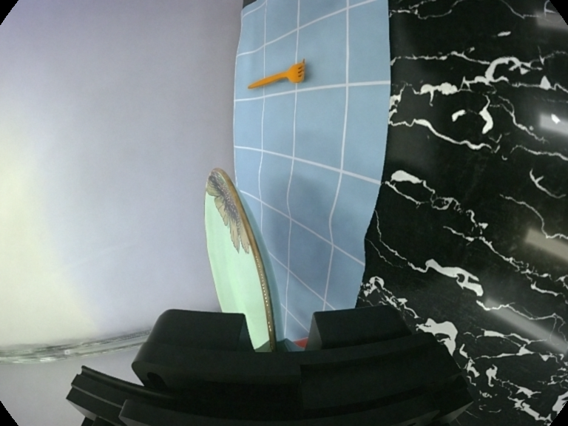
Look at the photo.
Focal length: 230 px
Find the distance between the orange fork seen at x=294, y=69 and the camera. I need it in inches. 9.3 inches
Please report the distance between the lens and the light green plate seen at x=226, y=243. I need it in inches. 9.6 inches
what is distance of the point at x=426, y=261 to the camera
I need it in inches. 6.1 inches
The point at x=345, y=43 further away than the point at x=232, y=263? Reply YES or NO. NO
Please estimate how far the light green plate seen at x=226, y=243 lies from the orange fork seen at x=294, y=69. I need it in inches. 8.3 inches
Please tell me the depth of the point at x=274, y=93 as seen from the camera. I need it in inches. 11.4 inches
